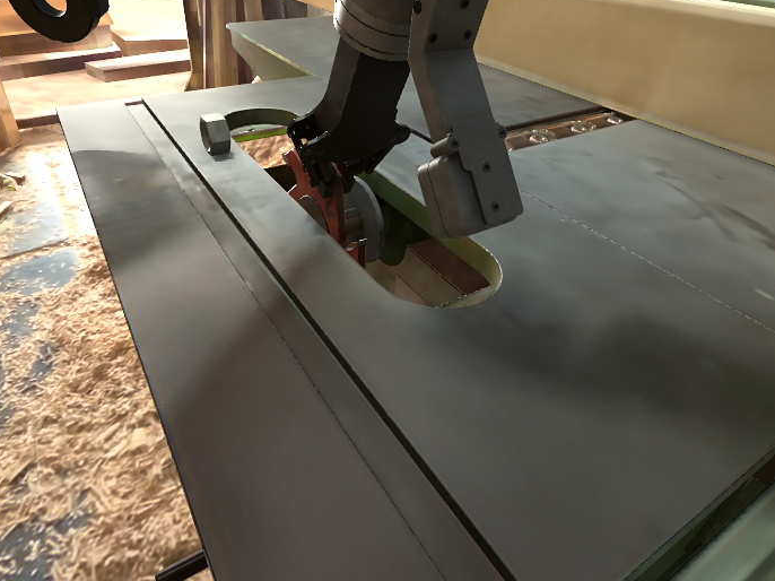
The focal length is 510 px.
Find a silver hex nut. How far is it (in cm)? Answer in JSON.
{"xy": [219, 144], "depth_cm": 46.3}
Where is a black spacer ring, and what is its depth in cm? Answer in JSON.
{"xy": [44, 22], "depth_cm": 40.4}
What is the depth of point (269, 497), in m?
0.205
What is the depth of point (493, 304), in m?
0.310
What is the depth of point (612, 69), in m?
0.614
